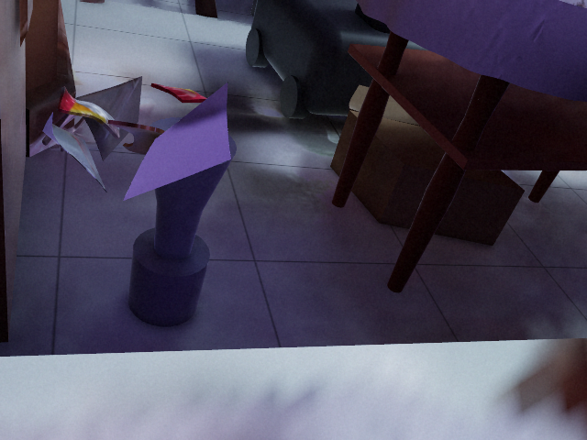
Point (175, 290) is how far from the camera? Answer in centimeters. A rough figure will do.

Approximately 79 centimetres.

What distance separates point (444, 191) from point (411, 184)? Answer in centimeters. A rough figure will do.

About 24 centimetres.

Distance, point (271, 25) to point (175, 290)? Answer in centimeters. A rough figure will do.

Looks like 94 centimetres.

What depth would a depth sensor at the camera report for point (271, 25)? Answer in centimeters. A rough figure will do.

Roughly 152 centimetres.

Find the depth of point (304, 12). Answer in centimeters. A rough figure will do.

About 139 centimetres.

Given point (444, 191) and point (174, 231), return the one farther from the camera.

The more distant is point (444, 191).

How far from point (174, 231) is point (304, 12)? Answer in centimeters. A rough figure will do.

roughly 82 centimetres

